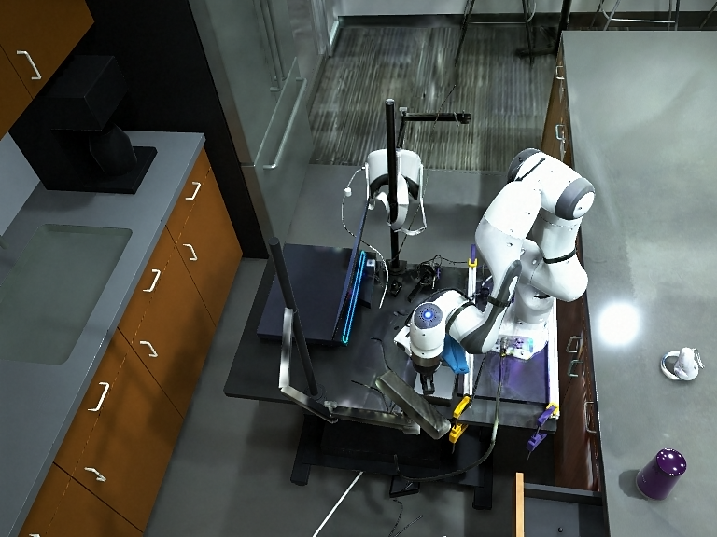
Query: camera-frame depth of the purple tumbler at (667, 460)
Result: 1.45 metres.
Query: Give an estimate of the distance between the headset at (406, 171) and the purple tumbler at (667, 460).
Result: 1.14 metres.
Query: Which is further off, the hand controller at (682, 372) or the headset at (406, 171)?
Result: The headset.
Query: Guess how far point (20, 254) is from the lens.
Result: 2.29 metres.
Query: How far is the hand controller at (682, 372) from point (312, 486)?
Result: 1.54 metres.
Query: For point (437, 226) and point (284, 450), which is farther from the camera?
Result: Point (437, 226).
